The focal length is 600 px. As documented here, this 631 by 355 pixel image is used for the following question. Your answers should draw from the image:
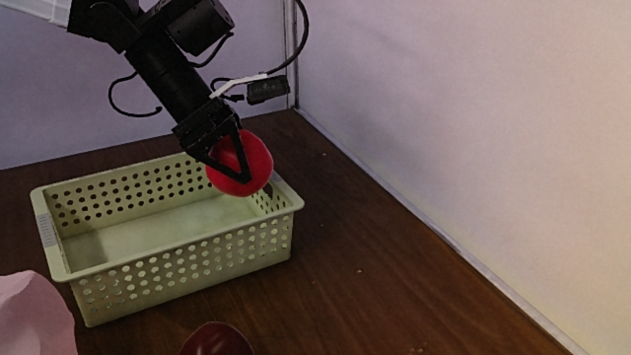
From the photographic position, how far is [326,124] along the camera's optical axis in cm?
114.5

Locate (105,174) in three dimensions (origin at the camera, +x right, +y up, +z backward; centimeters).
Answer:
(-28.4, 0.5, -81.3)

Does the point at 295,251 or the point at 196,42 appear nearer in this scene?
the point at 196,42

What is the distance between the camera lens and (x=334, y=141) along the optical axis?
1112 millimetres

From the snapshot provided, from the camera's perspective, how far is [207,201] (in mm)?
900

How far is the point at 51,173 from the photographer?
0.982 m

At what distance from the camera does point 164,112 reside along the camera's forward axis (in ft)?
3.793

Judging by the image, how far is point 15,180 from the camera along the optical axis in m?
0.962

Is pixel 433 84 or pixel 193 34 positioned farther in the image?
pixel 433 84

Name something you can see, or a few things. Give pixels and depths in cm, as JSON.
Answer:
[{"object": "pale green plastic basket", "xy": [193, 230], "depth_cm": 83.7}, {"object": "bright red apple", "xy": [253, 150], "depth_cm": 71.2}]

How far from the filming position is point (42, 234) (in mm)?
694

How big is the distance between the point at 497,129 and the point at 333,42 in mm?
413

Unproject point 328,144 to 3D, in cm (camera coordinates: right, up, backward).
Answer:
(2.3, 5.8, -105.9)

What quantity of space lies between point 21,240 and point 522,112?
0.673m

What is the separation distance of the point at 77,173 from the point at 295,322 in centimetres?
50.1

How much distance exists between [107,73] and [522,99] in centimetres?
73.2

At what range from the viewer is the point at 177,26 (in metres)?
0.682

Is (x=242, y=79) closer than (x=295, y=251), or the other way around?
(x=242, y=79)
